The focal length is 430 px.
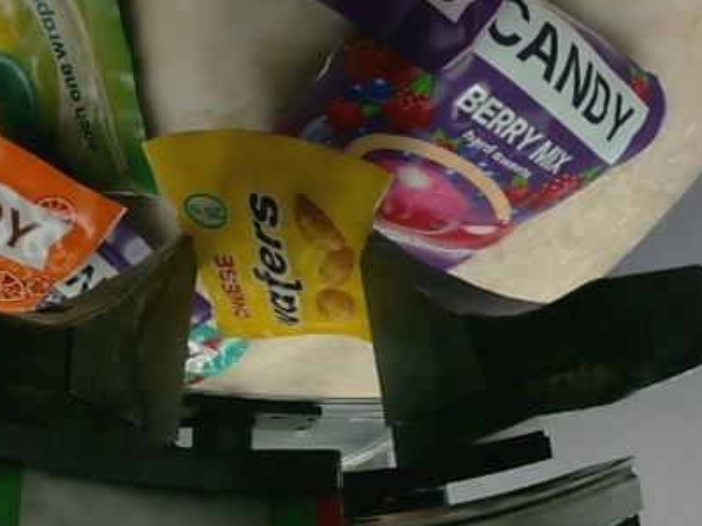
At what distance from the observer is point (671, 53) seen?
143mm

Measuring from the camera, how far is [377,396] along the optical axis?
0.439 metres

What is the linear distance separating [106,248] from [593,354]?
18.0 centimetres

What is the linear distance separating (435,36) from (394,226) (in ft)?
0.286

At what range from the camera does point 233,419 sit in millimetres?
385

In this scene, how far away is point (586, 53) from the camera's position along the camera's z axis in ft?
0.365

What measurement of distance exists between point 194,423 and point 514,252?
33.5cm

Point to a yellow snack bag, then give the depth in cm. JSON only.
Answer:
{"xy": [268, 192], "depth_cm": 11.9}

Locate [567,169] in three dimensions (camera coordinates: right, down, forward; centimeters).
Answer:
(8.0, -3.1, 14.0)

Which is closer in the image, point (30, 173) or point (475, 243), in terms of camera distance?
point (30, 173)

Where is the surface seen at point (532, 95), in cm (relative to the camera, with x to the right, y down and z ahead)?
(5.6, -4.7, 11.3)

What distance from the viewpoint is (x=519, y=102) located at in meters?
0.114

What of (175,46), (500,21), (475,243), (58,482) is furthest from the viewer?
(475,243)

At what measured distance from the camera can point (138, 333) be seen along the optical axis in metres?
0.086

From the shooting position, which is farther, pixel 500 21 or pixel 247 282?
pixel 247 282

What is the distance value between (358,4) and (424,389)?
0.297 feet

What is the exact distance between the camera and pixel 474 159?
0.135 metres

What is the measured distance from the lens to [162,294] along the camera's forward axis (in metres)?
0.104
